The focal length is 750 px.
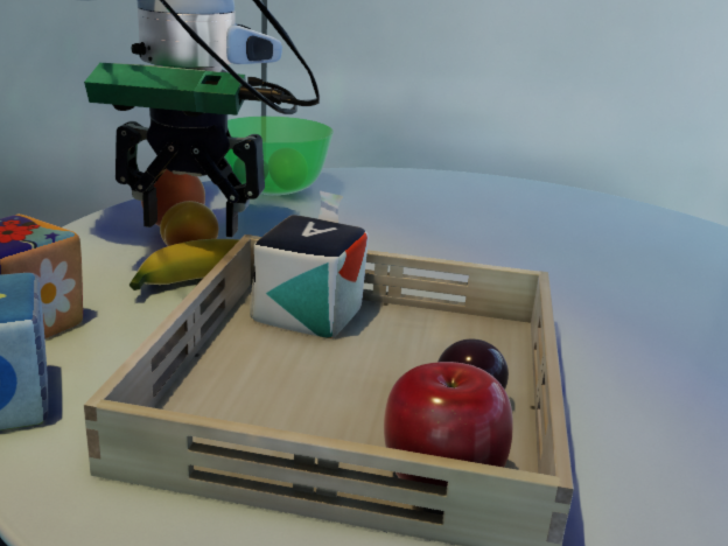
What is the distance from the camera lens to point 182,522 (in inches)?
16.82

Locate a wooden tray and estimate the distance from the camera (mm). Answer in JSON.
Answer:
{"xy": [300, 422], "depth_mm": 514}

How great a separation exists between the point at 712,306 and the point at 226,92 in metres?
0.507

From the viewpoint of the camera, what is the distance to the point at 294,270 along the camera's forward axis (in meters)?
0.606

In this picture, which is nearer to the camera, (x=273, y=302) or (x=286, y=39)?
(x=286, y=39)

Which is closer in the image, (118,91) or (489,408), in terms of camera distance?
(489,408)

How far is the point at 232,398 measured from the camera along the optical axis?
0.536 metres

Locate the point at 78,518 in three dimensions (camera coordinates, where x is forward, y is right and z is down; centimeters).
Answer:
(42.3, -16.3, 14.0)

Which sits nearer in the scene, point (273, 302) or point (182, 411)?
point (182, 411)

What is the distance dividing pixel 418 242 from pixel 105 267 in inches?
13.50

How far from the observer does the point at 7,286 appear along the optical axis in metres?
0.501

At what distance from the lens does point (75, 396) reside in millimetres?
535

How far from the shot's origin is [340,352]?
60.7 centimetres

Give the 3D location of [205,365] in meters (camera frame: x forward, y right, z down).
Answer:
(0.574, -0.121, 0.071)

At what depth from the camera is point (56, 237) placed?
593 mm

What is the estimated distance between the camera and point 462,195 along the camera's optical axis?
1.039m

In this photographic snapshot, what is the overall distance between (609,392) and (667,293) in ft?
0.754

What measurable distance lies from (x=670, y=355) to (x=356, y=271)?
10.92 inches
